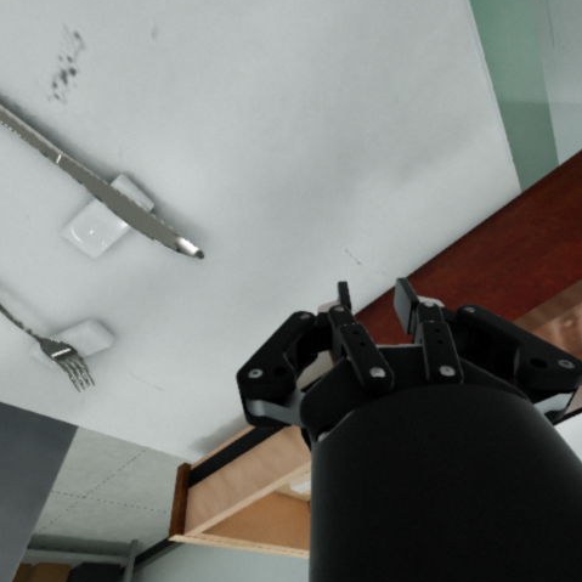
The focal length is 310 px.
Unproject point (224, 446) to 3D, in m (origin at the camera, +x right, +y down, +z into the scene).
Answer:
(-0.094, 0.226, 0.422)

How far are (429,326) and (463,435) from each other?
0.08 meters

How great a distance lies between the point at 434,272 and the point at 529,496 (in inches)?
12.18

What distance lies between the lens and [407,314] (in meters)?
0.17

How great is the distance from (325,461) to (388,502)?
0.03m

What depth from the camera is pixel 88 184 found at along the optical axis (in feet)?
0.82

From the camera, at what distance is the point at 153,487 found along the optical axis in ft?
4.77

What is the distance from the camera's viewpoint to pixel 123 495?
1.45m

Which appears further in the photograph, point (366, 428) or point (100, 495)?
point (100, 495)

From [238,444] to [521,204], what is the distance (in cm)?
43.6

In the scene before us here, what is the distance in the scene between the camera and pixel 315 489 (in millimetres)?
77

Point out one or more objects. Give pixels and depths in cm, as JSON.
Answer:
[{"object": "silver fork", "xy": [57, 349], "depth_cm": 31.9}, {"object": "silver knife", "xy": [37, 141], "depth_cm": 23.4}]

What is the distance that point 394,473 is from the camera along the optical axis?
0.06 metres

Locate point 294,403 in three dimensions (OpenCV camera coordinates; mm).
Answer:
(2, 45, 116)

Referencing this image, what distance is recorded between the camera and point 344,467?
0.226ft

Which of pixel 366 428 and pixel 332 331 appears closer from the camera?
pixel 366 428

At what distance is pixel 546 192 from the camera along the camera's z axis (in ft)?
0.98

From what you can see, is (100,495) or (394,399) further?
(100,495)
